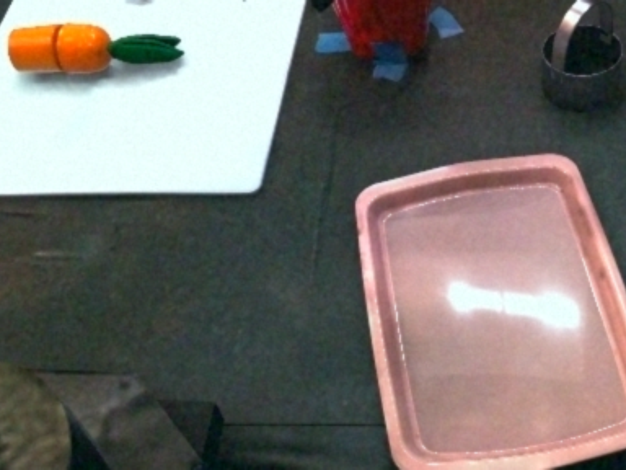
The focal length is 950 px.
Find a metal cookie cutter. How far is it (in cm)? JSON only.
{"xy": [555, 56], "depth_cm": 65.2}
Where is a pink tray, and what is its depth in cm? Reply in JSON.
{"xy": [511, 358], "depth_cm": 55.3}
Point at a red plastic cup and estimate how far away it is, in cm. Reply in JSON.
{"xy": [374, 26], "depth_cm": 70.3}
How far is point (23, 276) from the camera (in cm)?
65.3
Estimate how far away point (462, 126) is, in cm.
68.5
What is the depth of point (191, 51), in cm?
77.8
